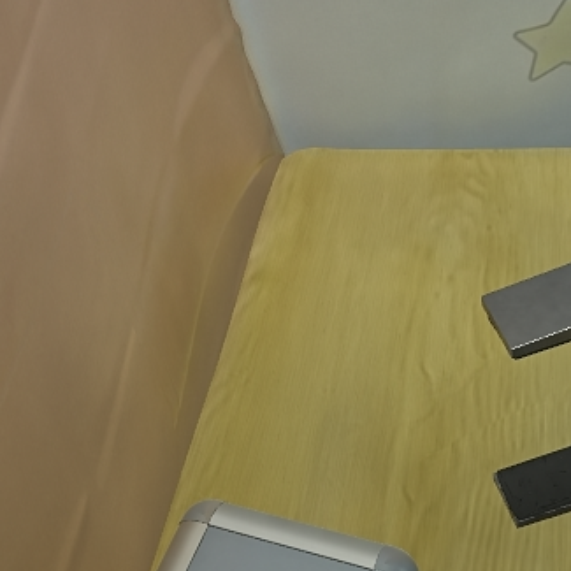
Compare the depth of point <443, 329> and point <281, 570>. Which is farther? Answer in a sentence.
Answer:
Point <443, 329> is deeper.
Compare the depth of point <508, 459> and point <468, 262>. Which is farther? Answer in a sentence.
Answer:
Point <468, 262> is deeper.
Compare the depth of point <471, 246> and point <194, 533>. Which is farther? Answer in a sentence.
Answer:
Point <471, 246> is deeper.
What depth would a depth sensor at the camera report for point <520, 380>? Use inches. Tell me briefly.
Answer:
Estimated at 28.7 inches.
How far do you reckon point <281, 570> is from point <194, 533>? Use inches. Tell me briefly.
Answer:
~1.5 inches
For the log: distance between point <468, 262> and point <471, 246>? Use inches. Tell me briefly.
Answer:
About 0.8 inches.
